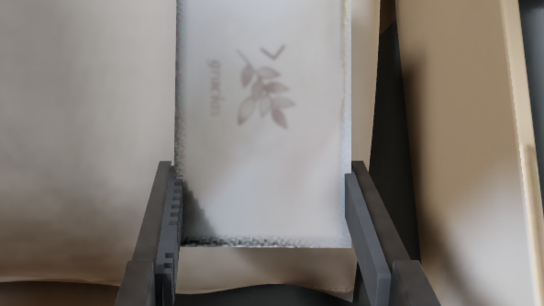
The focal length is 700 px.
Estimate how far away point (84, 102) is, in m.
0.241
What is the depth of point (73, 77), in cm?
24.3
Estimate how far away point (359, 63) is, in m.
0.267
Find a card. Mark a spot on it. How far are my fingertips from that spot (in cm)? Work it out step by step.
Where the fingertips would meet: pixel (260, 180), depth ~ 21.0 cm
Card: pixel (248, 190), depth ~ 20.1 cm
Ahead = object depth - fingertip depth = 20.1 - 21.0 = -0.9 cm
Right of the fingertips ~ -0.4 cm
Down from the fingertips ~ 0.2 cm
Distance = sqrt(ahead**2 + right**2 + down**2) = sqrt((-0.9)**2 + (-0.4)**2 + 0.2**2) = 1.0 cm
